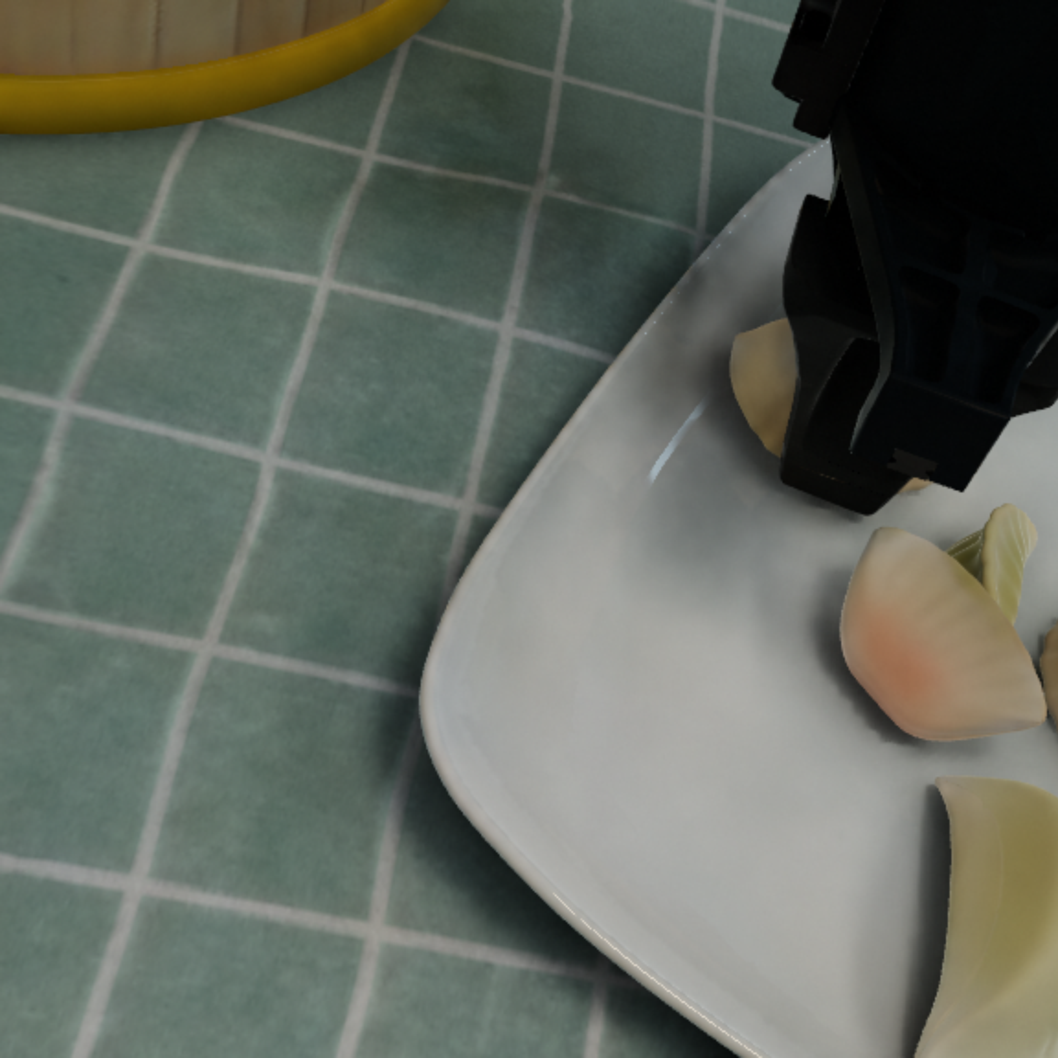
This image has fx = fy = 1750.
- the pinkish dumpling seen at x=919, y=656 depth estimate: 0.33 metres.
- the pinkish dumpling seen at x=919, y=656 length estimate: 0.04 metres.
- width of the pinkish dumpling seen at x=919, y=656 in scene: 0.03 metres.
